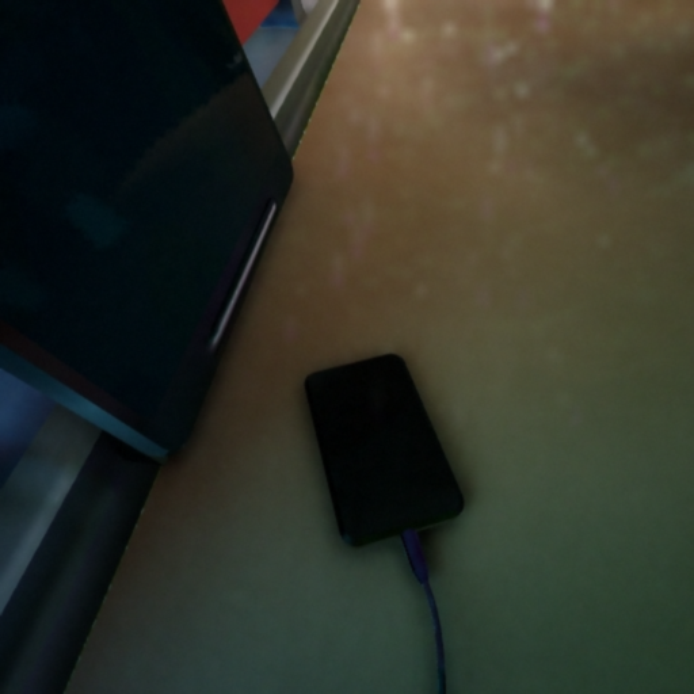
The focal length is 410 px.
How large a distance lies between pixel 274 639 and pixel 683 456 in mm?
239

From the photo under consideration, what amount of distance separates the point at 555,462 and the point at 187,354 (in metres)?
0.224

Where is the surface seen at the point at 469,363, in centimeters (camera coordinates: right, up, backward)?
(8.2, -1.1, -27.2)

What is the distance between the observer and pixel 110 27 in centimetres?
20.8

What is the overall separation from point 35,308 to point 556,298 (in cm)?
31.6

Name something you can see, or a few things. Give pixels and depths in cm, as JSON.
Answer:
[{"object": "black rectangular slab", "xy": [385, 439], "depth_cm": 23.0}]

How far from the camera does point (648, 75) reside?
0.522 metres

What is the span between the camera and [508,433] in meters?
0.242

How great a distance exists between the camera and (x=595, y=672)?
17.5 cm

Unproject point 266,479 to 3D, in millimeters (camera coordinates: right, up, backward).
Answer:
(-46, -76, -232)

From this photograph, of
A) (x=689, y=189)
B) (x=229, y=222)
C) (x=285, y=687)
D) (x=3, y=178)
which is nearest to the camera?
(x=3, y=178)

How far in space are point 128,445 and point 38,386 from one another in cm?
6.0

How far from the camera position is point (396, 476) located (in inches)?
8.55

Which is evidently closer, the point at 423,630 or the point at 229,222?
the point at 423,630

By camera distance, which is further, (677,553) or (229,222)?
(229,222)

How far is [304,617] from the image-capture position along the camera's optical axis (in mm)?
192

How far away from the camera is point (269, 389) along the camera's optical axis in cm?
26.8

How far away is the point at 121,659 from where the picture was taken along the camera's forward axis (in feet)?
0.609
